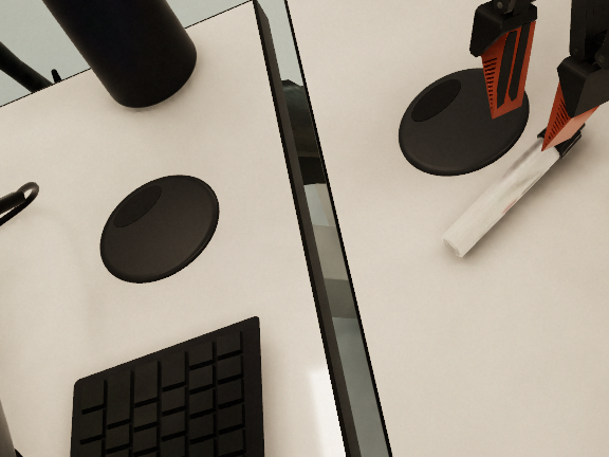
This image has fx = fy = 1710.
<question>Tell me the distance from the viewpoint to the black-capped marker at (491, 209). (in centimetres) A rough figure will do. Write numbers in words.</question>
<answer>one hundred six centimetres</answer>
<question>How far away from the viewer does the black round disc at (143, 237) sit? (in centimetres) A rough figure will do. Write numbers in words.</question>
<answer>one hundred seventeen centimetres</answer>
<question>what is distance of the point at (331, 23) to the camera
(in centimetres) A rough figure will do. Write numbers in words.</question>
<answer>one hundred twenty-four centimetres</answer>
<question>Now find how far the black-capped marker at (491, 209) is from the black round disc at (143, 237). (in centimetres) A rough figure will do. Write numbers in words.</question>
<answer>twenty-five centimetres</answer>
<question>Range to the point at (537, 113)? (in centimetres) A rough figure will do. Write numbers in words.</question>
<answer>one hundred eleven centimetres</answer>
